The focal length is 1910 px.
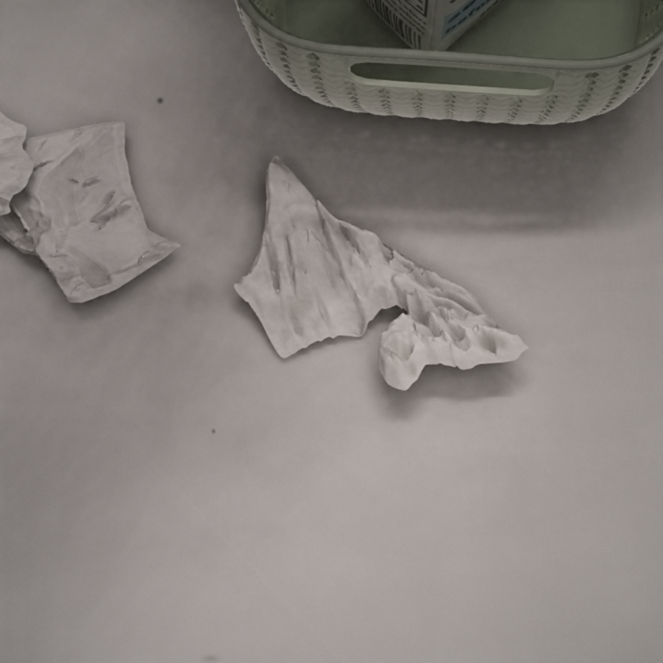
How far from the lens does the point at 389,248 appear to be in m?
0.651

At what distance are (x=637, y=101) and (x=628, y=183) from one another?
0.031 metres

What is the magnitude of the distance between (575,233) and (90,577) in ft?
0.662

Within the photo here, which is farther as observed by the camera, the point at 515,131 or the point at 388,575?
the point at 515,131

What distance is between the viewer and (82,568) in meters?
0.630

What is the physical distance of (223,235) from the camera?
661 mm

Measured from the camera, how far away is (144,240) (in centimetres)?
64.9

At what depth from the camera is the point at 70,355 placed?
0.651 meters

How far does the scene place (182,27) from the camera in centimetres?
68.4

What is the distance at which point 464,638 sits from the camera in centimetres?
61.9

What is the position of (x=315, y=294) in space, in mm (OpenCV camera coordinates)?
(-5, -12, 643)

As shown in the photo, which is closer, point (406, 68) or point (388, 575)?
point (388, 575)

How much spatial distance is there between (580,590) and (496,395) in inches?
2.78

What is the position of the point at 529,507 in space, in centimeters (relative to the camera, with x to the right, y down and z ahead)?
(6.5, 5.8, 63.0)

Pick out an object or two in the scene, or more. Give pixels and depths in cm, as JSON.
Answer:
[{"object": "white crumpled tissue", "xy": [52, 215], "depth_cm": 65.4}]

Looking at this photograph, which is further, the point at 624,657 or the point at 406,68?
the point at 406,68

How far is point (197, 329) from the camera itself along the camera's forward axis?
65.2 centimetres

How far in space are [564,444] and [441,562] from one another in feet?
0.188
